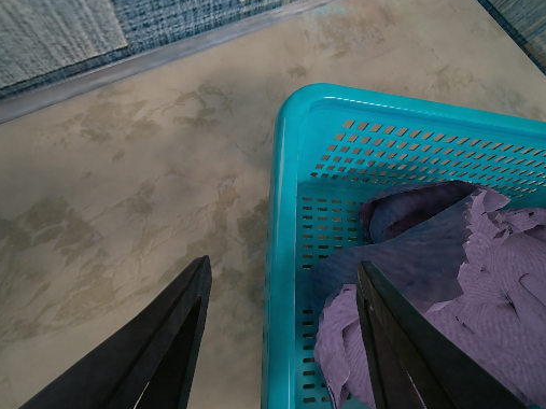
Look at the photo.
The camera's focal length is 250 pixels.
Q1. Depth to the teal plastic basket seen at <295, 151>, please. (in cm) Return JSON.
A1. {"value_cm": 13.7}

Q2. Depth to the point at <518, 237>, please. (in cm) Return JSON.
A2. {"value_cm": 23.7}

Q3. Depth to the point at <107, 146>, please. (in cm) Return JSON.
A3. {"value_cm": 21.6}

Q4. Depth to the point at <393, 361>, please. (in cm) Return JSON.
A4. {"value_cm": 8.5}

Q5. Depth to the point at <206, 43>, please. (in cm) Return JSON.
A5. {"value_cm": 28.8}

